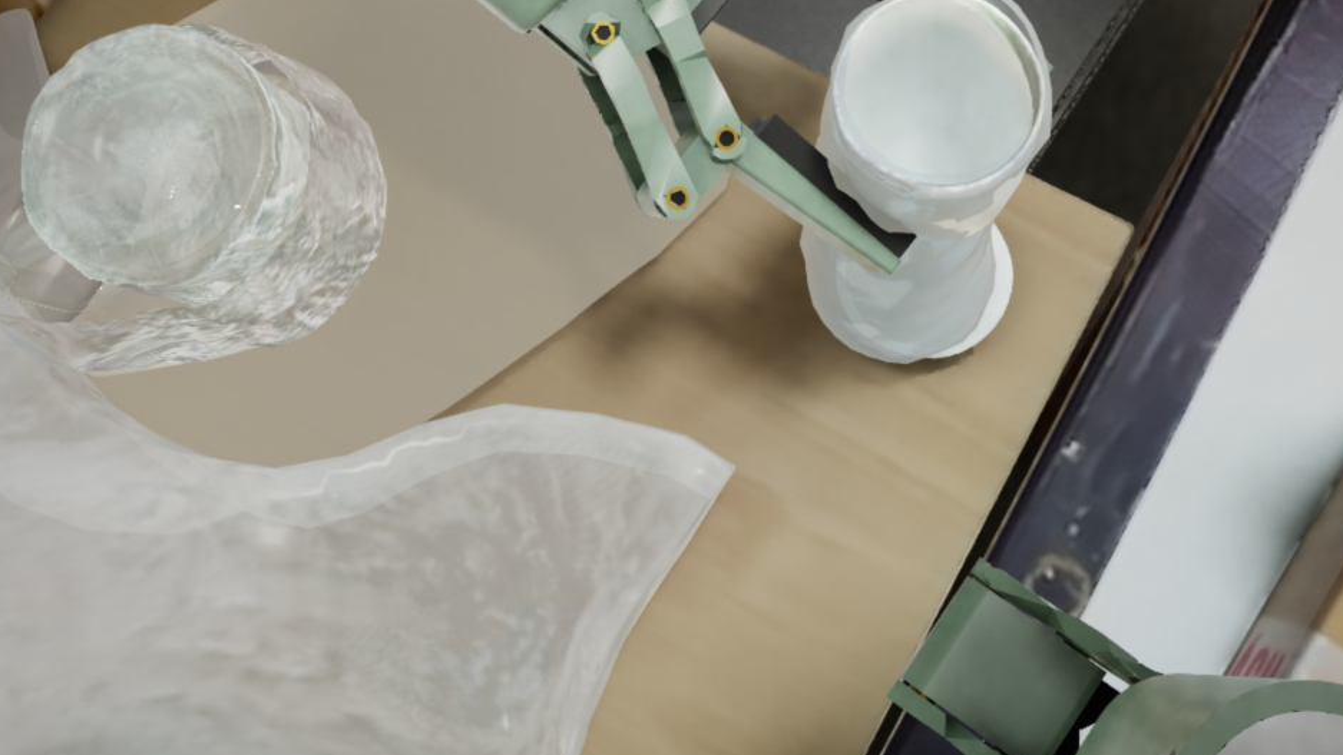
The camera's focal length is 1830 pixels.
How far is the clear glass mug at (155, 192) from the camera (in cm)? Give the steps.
True size ≈ 8.9 cm
Edge pixels: (124, 293), (205, 34)
Size in pixels = √((205 − 124)² + (293 − 34)²) = 271 px
Distance from the camera = focal length × true size ÷ size in pixels = 1830 × 8.9 ÷ 271 = 60.1 cm
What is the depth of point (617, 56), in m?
0.454
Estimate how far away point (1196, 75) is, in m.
1.491
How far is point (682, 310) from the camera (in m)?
0.670
